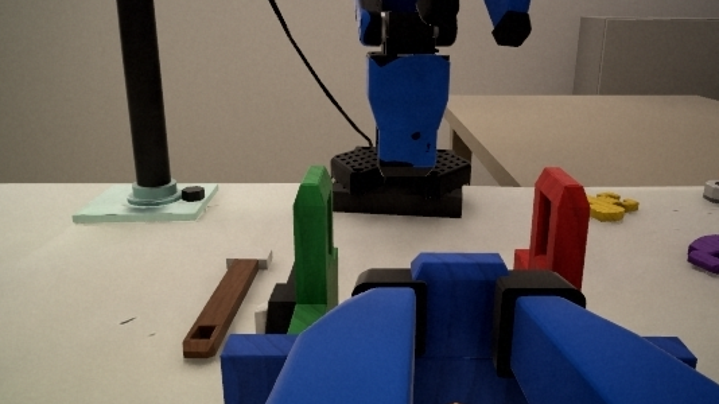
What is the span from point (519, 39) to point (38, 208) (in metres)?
0.382

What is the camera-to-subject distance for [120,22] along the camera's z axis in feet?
1.333

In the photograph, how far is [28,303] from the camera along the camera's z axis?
308 millimetres

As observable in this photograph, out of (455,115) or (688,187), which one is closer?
(688,187)

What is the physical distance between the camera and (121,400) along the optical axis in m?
0.232

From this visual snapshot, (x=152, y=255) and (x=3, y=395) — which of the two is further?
(x=152, y=255)

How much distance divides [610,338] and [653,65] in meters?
2.000

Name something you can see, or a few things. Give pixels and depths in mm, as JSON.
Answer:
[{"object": "purple plate", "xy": [708, 257], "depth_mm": 342}, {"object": "yellow plate", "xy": [611, 205], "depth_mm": 434}, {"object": "green wall", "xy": [311, 291], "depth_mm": 132}, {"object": "key bar", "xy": [241, 267], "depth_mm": 331}]

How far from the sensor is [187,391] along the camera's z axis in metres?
0.237

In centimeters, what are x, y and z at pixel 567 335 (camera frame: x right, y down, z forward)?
(2.7, 1.7, 7.5)

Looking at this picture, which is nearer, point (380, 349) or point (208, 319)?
point (380, 349)

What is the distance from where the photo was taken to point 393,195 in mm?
432

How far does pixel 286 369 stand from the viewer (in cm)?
6.9

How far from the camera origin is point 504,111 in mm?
908

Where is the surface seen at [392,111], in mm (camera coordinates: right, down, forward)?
(22, -59, 381)

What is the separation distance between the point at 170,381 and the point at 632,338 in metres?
0.210

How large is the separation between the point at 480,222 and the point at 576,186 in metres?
0.299

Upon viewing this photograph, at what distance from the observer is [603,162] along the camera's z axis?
60.4 centimetres
